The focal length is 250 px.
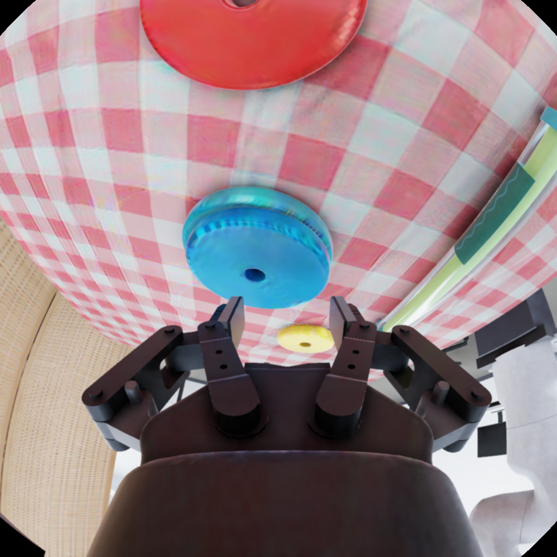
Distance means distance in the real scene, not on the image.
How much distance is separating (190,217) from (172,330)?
88 mm

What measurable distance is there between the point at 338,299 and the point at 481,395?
96mm

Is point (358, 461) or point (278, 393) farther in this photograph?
point (278, 393)

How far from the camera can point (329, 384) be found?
64mm

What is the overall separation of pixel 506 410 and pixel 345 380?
503 mm

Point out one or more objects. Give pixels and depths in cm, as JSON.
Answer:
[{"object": "yellow ring disc", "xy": [299, 339], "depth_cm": 31.9}, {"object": "toy pump", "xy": [517, 192], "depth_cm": 9.4}, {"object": "blue ring disc", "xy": [258, 272], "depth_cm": 19.5}]

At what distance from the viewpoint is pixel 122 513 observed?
1.9cm

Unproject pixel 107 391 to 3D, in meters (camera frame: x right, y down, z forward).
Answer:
(-0.056, 0.037, 0.065)

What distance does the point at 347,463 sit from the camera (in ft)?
0.08

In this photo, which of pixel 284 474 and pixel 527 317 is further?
pixel 527 317

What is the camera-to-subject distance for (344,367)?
0.244 ft

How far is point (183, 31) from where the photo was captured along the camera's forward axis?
0.07m

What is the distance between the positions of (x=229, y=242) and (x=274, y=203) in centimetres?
3.7

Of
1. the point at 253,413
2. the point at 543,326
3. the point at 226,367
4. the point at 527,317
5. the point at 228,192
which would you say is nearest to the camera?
the point at 253,413

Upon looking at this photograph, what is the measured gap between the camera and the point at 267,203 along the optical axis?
0.14m

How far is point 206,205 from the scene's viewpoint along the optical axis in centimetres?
15.3

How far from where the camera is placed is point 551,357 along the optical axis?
0.784 feet

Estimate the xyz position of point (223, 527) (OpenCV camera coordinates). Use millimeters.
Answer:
(-6, 26, 17)
